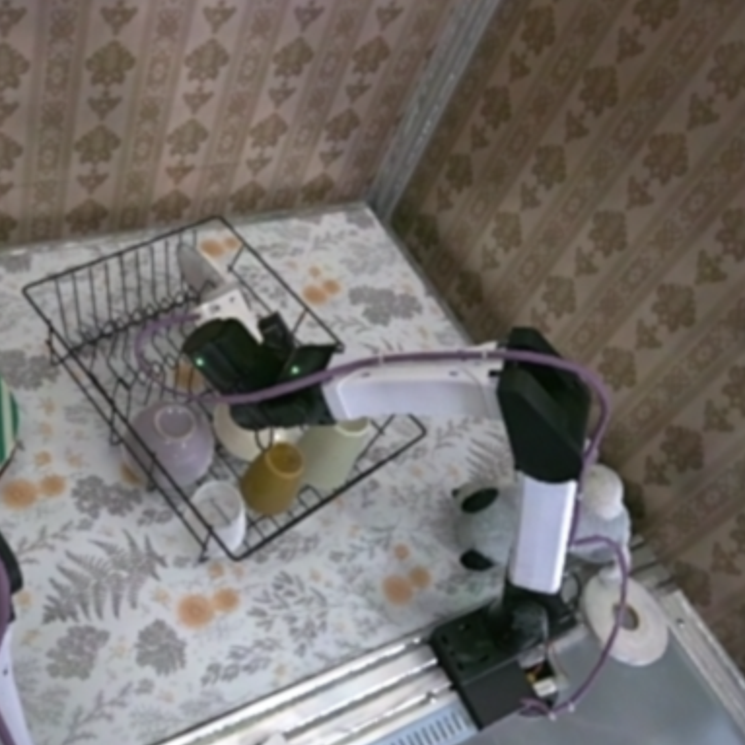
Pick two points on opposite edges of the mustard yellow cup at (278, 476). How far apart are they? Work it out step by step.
Real span ~ 9.7 cm
Edges: (249, 506), (302, 453)
Span in pixels = sqrt((302 - 249)**2 + (506 - 453)**2) = 75 px
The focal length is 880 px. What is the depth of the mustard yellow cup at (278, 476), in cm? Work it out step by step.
Depth = focal length * real span / span in pixels = 880 * 9.7 / 75 = 113.8 cm
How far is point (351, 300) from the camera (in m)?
1.433
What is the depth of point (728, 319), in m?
1.107
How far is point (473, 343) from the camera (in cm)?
152.2
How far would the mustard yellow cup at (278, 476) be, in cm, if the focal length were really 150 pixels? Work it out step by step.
Depth = focal length * real span / span in pixels = 150 * 9.7 / 75 = 19.4 cm
